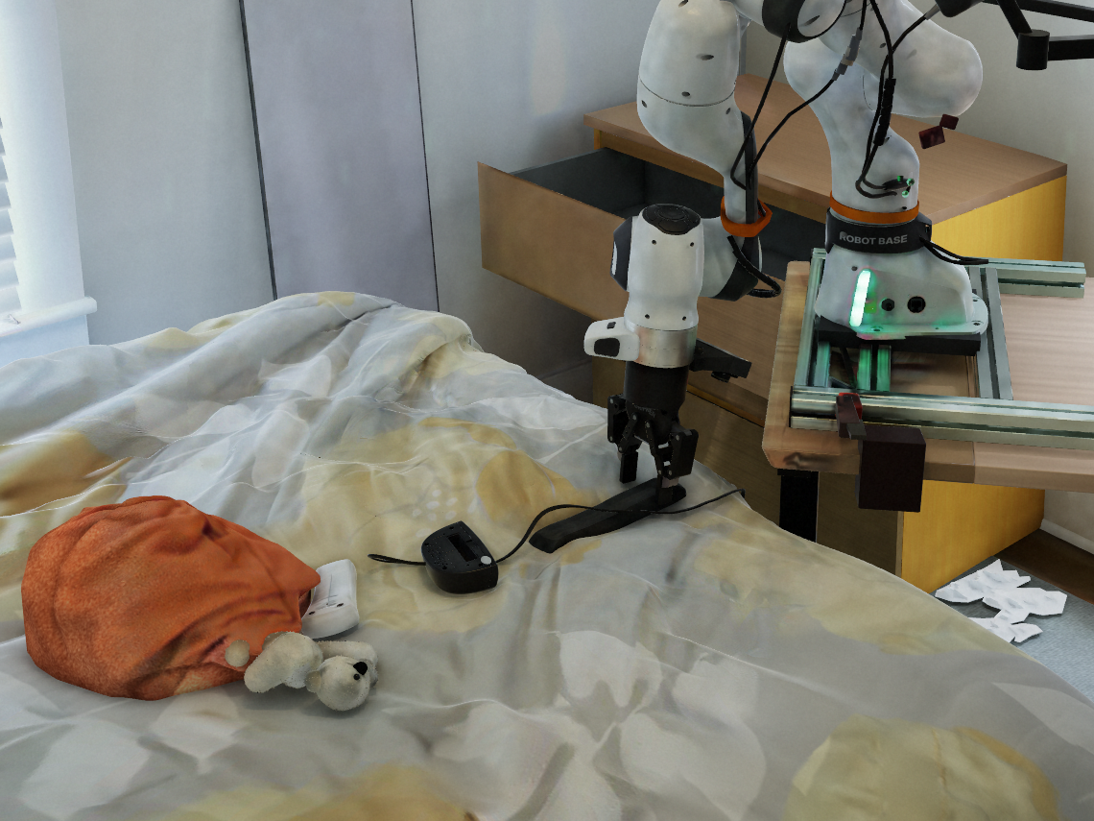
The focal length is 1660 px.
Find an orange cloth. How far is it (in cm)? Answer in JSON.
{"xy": [112, 608], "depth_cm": 168.4}
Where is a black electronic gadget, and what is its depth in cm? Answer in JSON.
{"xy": [455, 562], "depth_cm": 185.6}
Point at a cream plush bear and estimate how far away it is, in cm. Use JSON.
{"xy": [324, 673], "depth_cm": 164.0}
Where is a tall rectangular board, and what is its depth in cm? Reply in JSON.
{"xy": [347, 88], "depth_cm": 299.3}
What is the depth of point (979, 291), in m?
2.29
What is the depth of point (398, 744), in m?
1.60
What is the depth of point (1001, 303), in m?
2.35
